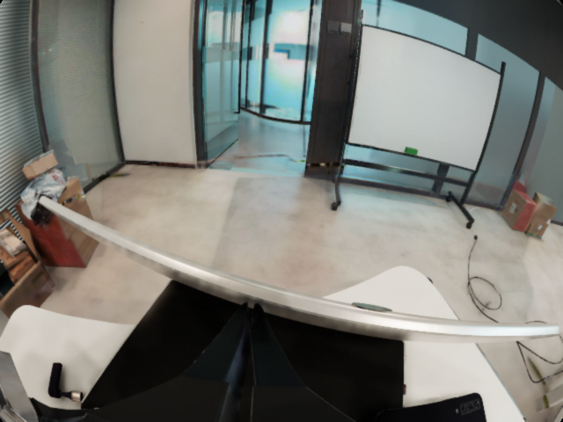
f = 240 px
[request] The spot at pixel <386, 80> is how far from the camera? Roughly is fine. Reply in plain English.
[reply] Close to 1.44 m.
[request] Estimate how far from the lens the spot at pixel <459, 297> is. Roughly is fine. Reply in plain English.
[reply] It's 1.10 m away.
[request] I want to know how far the spot at pixel <352, 251> is from the camera. Roughly is fine. Reply in plain English.
[reply] 1.43 m, roughly.
[request] Does the spot at pixel <91, 294> lie farther from the camera than the spot at pixel <427, 374>?
[reply] Yes.
[request] I want to know how far the spot at pixel <293, 288> is from the camera. Roughly is fine. Reply in plain English.
[reply] The depth is 1.17 m.
[request] How far does the camera sit from the spot at pixel <16, 261>? Roughly is fine. Reply in plain English.
[reply] 0.71 m, roughly.
[request] Distance from the spot at pixel <91, 294> to the spot at pixel <459, 297>? Roughly is fine. Reply in plain English.
[reply] The distance is about 2.09 m.
[request] Measure the spot at pixel <427, 374> to the spot at pixel <16, 261>, straight line. Roughly is fine. Reply in plain English.
[reply] 1.70 m
